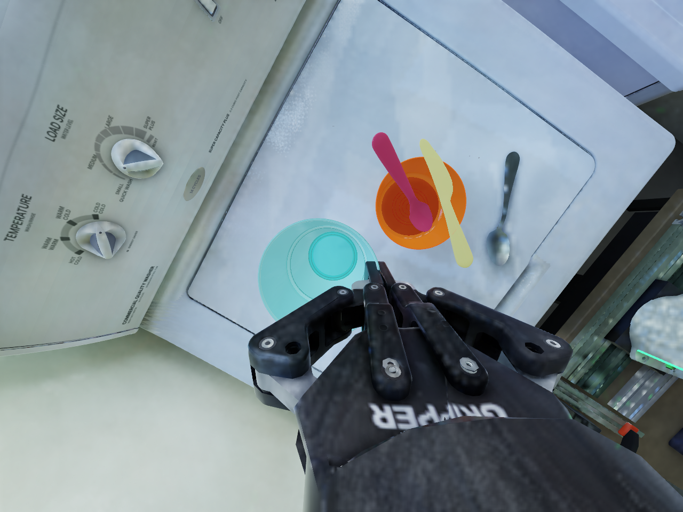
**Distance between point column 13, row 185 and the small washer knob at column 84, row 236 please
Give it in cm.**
5.9 centimetres

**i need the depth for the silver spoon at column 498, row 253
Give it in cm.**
34.1 centimetres

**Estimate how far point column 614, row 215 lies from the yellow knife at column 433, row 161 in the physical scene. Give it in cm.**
31.2 centimetres

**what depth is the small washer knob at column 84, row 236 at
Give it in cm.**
23.3 centimetres

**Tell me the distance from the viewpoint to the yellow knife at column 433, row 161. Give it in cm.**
28.3 centimetres

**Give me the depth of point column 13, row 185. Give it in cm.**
19.1 centimetres

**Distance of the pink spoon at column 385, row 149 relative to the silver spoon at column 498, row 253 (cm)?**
23.6 centimetres

